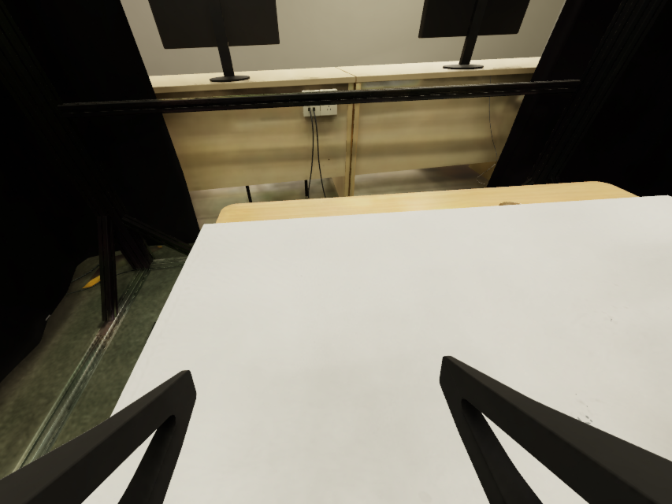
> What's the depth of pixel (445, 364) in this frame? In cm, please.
Approx. 10.1 centimetres
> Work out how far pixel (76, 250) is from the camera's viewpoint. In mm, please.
Approx. 1185 millimetres
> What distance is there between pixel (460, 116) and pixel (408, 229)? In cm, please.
Approx. 140.5 centimetres
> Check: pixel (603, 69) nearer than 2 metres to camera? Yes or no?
Yes
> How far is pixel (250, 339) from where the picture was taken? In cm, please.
Approx. 24.4 centimetres
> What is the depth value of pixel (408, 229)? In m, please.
Approx. 0.394 metres
